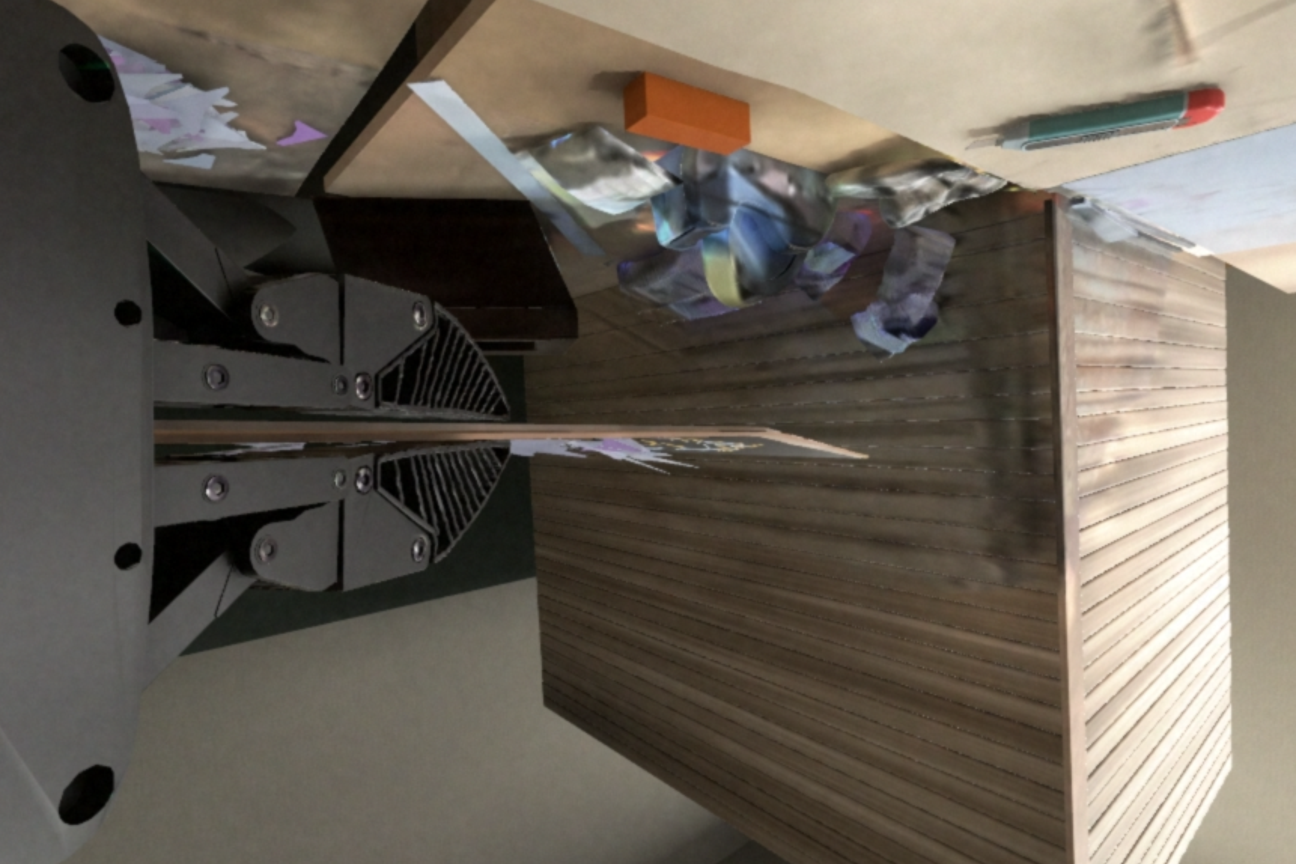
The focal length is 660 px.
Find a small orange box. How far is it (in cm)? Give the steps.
Pixel: (696, 121)
Opposite edges: (623, 98), (750, 129)
Size in pixels = √((750 - 623)² + (129 - 98)²) = 131 px
Physical size ≈ 9.7 cm
Depth = focal length × physical size / size in pixels = 660 × 9.7 / 131 = 48.9 cm
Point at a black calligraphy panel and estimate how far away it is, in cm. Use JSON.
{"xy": [801, 446], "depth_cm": 35.5}
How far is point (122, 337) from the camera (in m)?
0.066
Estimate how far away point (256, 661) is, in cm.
167.8
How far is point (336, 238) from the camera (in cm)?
65.1
